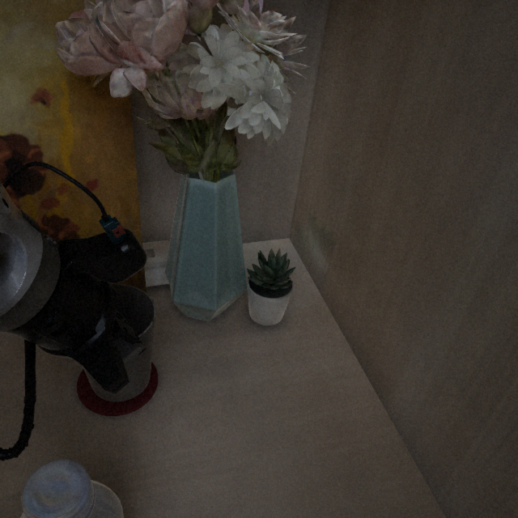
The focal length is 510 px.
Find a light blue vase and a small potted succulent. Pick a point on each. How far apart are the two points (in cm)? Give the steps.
Light blue vase: at (210, 287), depth ≈ 61.2 cm
Small potted succulent: at (266, 283), depth ≈ 64.8 cm
Difference in the image plane ≈ 6.7 cm
Depth difference = 64.8 - 61.2 = 3.6 cm
Total distance = √(difference in the image plane² + depth difference²) = √(6.7² + 3.6²) = 7.6 cm
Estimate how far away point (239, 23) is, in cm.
46.6
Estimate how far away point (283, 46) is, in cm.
49.5
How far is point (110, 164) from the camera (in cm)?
56.9
